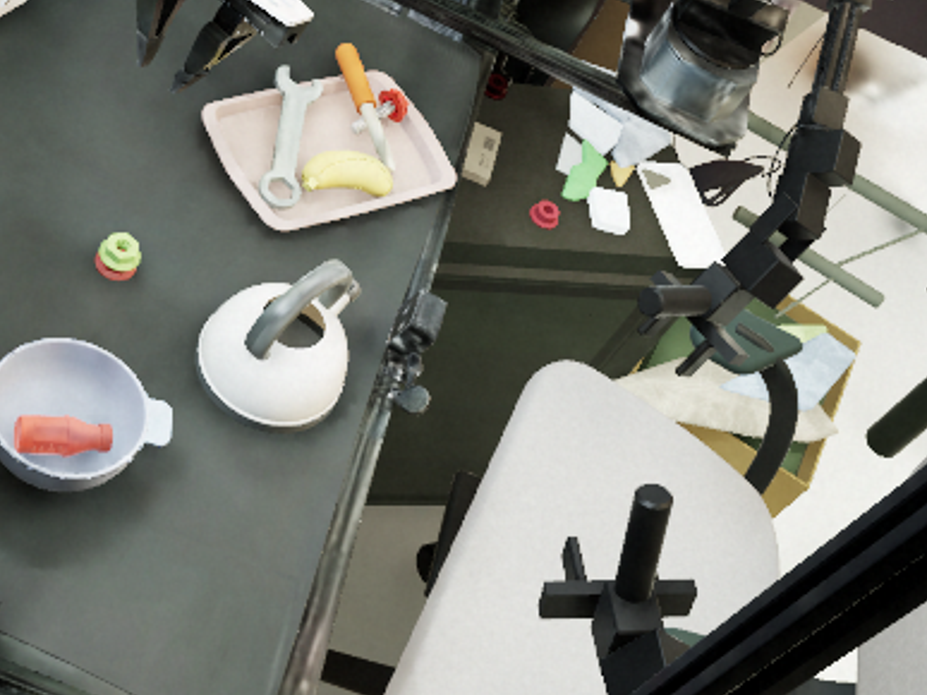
Please report the distance between the lens and the white kettle. Reply in plain English. From where the picture was taken, the white kettle is about 117.2 cm away.
I want to know how far the yellow banana is from the camera. Reply in plain English. The camera is separated from the yellow banana by 134.7 cm.
Does a 20 cm opening suffice to grasp the white kettle across its width? Yes or no? Yes.
Please report the distance between the lens and the bowl seen at 25,379. Reply in plain English. The bowl seen at 25,379 has a depth from the camera of 113.4 cm.
